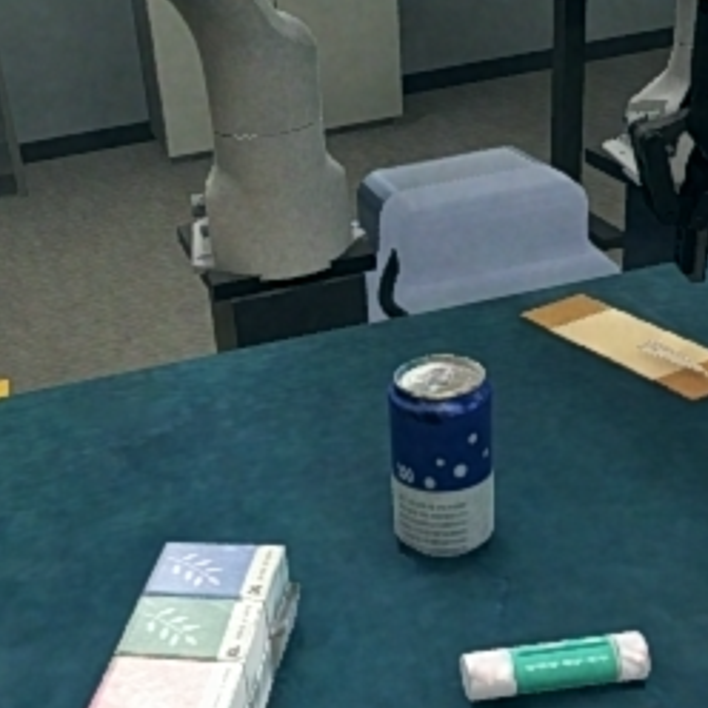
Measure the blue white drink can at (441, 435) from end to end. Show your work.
Real size ≈ 12.7 cm
Edges: (441, 354), (441, 555)
Size in pixels = 555 - 354 = 201 px
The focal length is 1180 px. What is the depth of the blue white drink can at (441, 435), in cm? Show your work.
Distance = focal length · real size / size in pixels = 1180 · 12.7 / 201 = 74.6 cm
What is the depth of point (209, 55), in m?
1.102
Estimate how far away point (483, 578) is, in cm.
73.1
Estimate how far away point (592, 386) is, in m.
0.926
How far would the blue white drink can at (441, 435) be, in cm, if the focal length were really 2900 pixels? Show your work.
Distance = focal length · real size / size in pixels = 2900 · 12.7 / 201 = 183.2 cm
